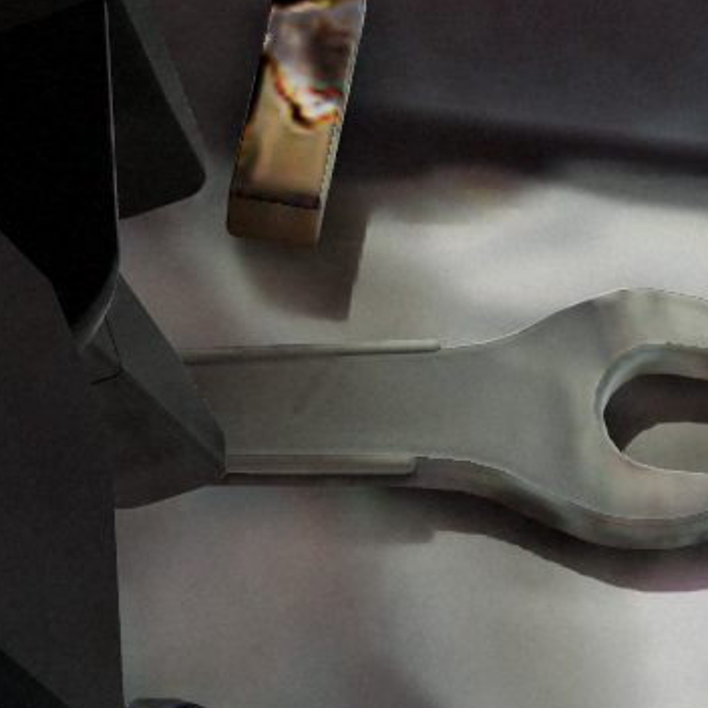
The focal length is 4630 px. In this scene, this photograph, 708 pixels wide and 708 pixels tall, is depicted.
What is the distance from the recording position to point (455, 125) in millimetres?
457

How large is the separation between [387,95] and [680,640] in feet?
0.224

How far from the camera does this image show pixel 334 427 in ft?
1.405

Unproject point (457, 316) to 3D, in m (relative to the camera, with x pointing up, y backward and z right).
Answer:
(0.004, -0.443, 0.010)

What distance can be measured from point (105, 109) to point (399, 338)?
0.355ft

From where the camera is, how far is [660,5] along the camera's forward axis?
46.8 centimetres

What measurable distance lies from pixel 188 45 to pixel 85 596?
0.164 metres

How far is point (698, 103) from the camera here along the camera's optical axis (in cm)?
46.1

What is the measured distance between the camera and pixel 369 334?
441 millimetres

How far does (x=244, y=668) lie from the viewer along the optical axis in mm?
418

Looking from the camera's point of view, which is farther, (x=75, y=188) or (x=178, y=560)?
(x=178, y=560)

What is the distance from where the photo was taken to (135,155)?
41.7cm

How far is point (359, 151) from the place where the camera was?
45.4 centimetres

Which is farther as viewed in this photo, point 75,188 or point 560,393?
point 560,393

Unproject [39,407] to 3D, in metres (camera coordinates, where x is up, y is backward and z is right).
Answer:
(-0.004, -0.306, -0.021)

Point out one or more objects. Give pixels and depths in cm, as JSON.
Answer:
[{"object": "small rectangular block", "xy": [308, 21], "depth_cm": 45.3}, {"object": "silver wrench", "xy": [521, 451], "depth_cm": 42.8}]

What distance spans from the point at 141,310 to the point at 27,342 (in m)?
0.077
